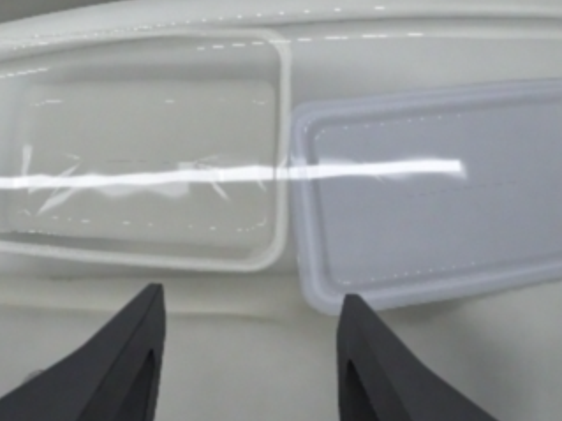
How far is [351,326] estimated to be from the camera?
0.101 metres

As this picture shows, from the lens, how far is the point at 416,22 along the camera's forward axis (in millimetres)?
200

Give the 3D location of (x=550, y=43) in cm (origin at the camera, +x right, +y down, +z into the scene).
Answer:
(12.5, -7.5, 20.0)

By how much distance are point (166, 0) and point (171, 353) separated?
234mm

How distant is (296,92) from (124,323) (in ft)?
0.465

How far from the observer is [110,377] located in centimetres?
7.0

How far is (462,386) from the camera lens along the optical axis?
223mm

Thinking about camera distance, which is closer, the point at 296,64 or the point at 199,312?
the point at 296,64

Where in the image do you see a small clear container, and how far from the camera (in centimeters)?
(80, 108), 20.8 centimeters

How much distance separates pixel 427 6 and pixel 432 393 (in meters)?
0.172

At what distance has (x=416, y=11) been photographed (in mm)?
194

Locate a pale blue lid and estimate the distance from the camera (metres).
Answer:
[478,240], 0.191 metres

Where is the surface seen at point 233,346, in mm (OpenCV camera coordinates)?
(-32, 92, 330)

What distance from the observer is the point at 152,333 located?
9.7 cm

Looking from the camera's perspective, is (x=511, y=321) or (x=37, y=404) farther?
(x=511, y=321)

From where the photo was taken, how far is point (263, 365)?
326 mm

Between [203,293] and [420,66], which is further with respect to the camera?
[203,293]

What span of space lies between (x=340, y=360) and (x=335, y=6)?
0.478 ft

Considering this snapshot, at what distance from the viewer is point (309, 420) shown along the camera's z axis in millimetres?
312
